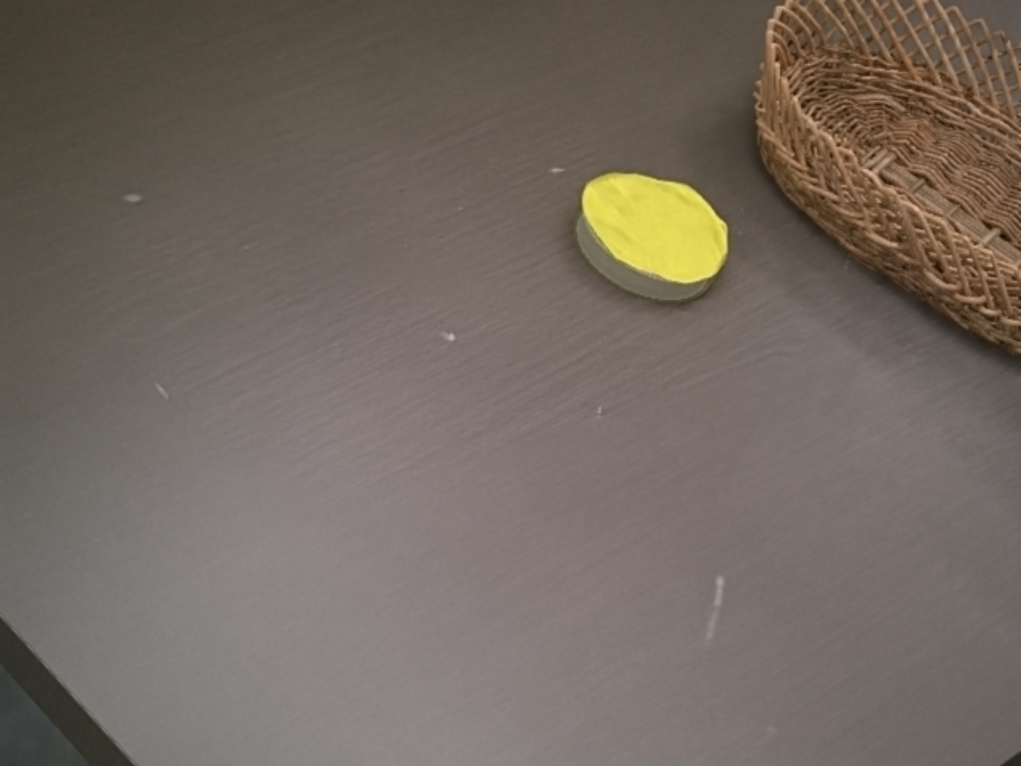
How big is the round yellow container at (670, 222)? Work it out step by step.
Actual span: about 8.9 cm
Edges: (577, 212), (724, 261)
Span in the image = sqrt((724 - 577)^2 + (261 - 212)^2) = 155 px
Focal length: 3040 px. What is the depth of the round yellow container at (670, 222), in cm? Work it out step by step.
Distance from the camera = focal length * actual span / span in the image = 3040 * 8.9 / 155 = 174.6 cm
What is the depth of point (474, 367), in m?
1.637
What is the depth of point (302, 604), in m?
1.466
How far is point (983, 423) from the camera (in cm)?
176.3
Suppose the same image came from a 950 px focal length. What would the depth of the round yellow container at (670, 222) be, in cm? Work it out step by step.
Distance from the camera = focal length * actual span / span in the image = 950 * 8.9 / 155 = 54.5 cm
